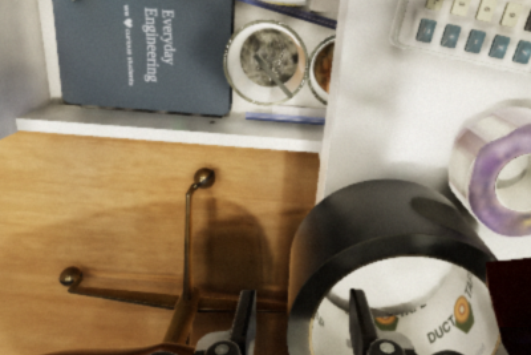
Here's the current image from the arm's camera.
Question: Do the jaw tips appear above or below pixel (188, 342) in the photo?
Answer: above

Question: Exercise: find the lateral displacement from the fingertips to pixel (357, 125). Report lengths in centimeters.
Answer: 2.7 cm to the right

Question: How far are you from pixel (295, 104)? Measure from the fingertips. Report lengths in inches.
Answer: 11.1 in

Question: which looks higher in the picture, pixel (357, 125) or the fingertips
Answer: pixel (357, 125)

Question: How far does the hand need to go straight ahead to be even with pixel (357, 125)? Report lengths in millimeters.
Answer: 15 mm

